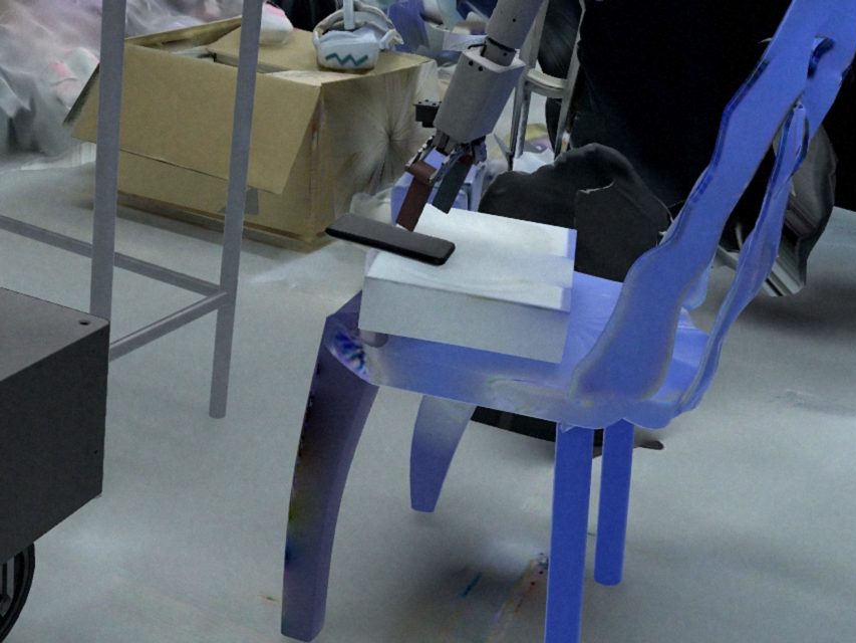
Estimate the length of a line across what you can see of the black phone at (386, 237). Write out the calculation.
Actual span ≈ 13.6 cm
Endpoints: (333, 223), (450, 255)
Apparent span = √((450 - 333)² + (255 - 223)²) = 121 px
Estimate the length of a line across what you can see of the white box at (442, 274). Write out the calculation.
Actual span ≈ 20.6 cm
Endpoints: (373, 262), (571, 297)
Apparent span = √((571 - 373)² + (297 - 262)²) = 201 px
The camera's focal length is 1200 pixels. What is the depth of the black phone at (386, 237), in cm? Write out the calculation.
Distance from the camera = focal length × actual span / apparent span = 1200 × 13.6 / 121 = 134.9 cm
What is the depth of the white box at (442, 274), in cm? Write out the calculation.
Distance from the camera = focal length × actual span / apparent span = 1200 × 20.6 / 201 = 123.0 cm
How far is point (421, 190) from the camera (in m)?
1.216
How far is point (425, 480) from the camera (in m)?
1.640
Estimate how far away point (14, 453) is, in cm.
109.1
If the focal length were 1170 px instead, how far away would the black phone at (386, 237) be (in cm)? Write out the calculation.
Distance from the camera = focal length × actual span / apparent span = 1170 × 13.6 / 121 = 131.5 cm
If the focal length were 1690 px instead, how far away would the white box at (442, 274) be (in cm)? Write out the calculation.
Distance from the camera = focal length × actual span / apparent span = 1690 × 20.6 / 201 = 173.2 cm
